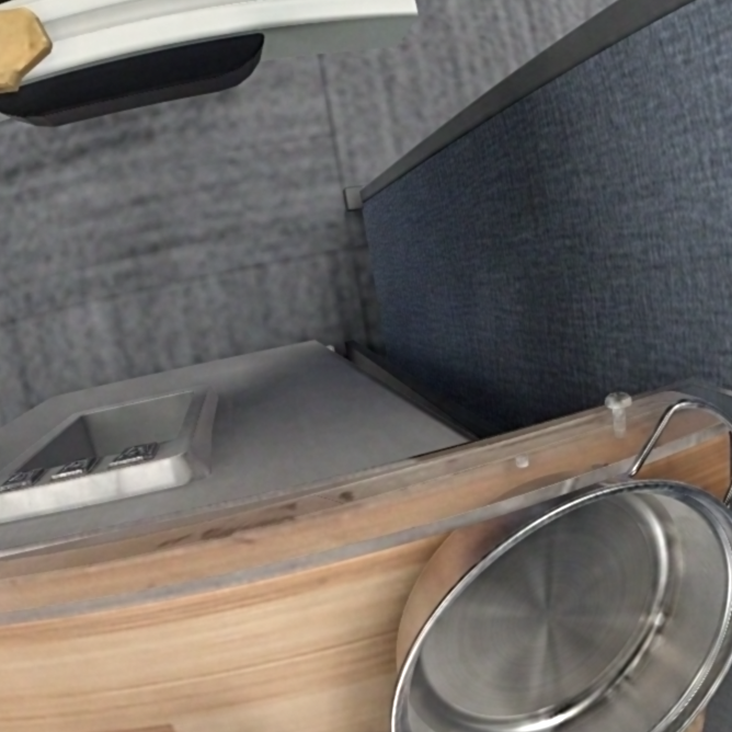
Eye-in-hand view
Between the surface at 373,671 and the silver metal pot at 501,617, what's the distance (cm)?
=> 3.6 cm.
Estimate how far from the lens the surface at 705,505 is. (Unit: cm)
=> 11.6 cm.
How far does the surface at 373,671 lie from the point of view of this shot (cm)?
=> 13.3 cm.
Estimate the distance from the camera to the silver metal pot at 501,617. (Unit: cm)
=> 13.7 cm.
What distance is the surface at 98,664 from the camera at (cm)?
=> 11.8 cm.
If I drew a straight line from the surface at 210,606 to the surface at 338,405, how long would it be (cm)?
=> 20.6 cm.
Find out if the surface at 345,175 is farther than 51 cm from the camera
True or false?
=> True.
